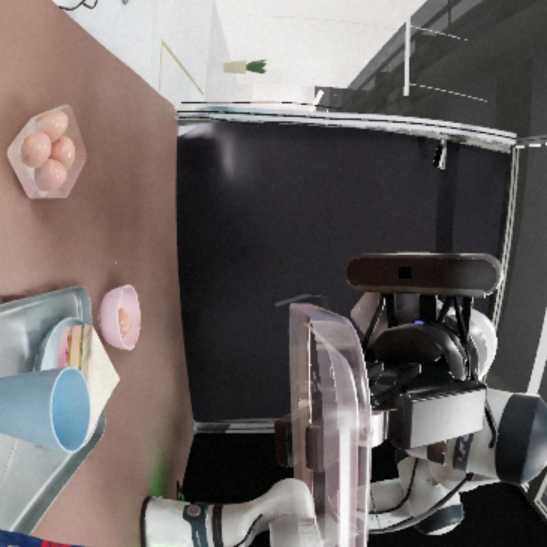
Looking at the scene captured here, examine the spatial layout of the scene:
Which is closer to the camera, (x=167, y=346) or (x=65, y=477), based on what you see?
(x=65, y=477)

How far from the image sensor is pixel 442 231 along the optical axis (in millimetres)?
1274

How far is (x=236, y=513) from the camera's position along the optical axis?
0.704 meters

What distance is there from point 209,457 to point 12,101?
1.230 m

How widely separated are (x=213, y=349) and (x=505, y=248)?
1.168 m

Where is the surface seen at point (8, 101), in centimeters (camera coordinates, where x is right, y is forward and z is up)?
(-30.9, 33.8, 21.2)

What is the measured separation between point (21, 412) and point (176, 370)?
0.929m

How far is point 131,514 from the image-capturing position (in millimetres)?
630

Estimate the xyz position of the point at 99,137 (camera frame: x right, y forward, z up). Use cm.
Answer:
(-31.3, 60.8, 25.2)

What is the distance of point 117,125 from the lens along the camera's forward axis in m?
0.683

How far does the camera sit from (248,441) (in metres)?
1.342

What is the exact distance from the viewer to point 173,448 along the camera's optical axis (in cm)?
103.7

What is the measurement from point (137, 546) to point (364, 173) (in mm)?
1253

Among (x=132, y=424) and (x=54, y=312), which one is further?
(x=132, y=424)

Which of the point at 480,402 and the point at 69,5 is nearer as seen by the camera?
the point at 480,402

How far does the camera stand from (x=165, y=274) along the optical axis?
1.099 meters

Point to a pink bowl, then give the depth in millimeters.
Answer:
(105, 310), 606 millimeters

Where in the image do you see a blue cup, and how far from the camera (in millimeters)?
[26,406], 273 millimeters

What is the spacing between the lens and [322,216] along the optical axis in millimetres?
1267
